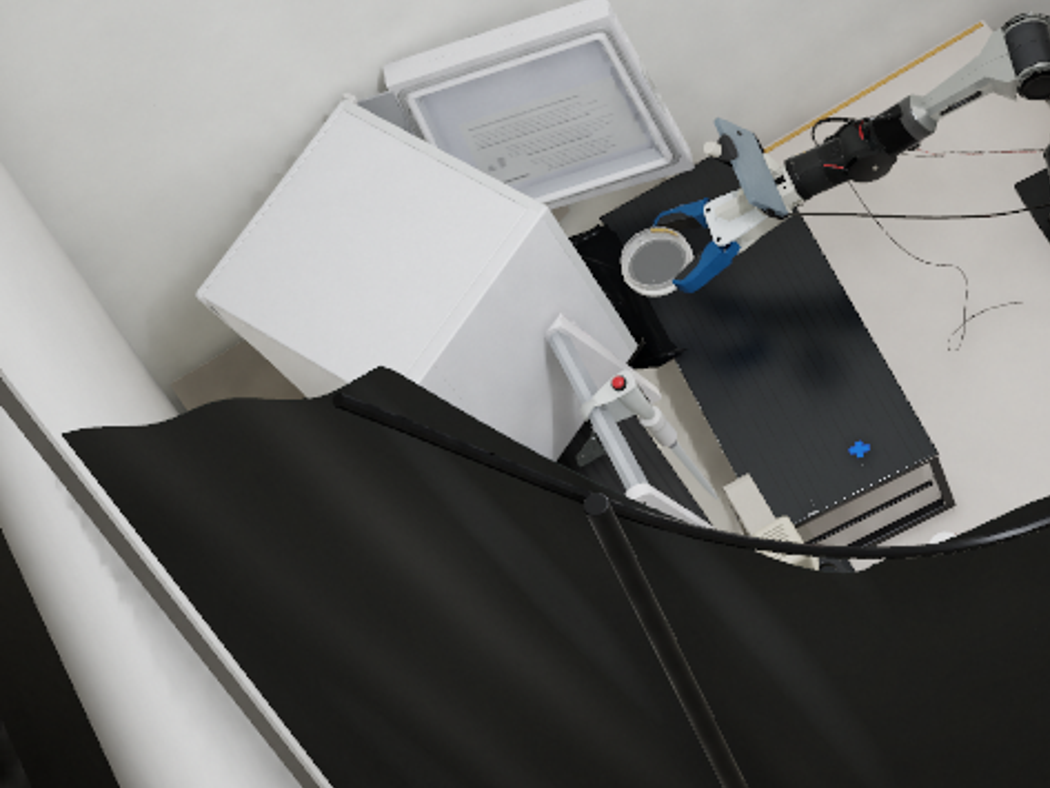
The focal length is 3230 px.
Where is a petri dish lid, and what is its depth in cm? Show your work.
Pixel: (640, 265)
Edges: (633, 286), (673, 231)
Apparent size = √((673 - 633)² + (286 - 231)²) = 68 px
True size ≈ 9.2 cm
Depth = focal length · true size / apparent size = 3230 · 9.2 / 68 = 437.0 cm
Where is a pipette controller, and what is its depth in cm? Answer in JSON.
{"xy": [618, 394], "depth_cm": 386.5}
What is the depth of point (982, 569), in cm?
315.4
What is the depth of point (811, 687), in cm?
319.8
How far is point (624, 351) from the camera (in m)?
4.134
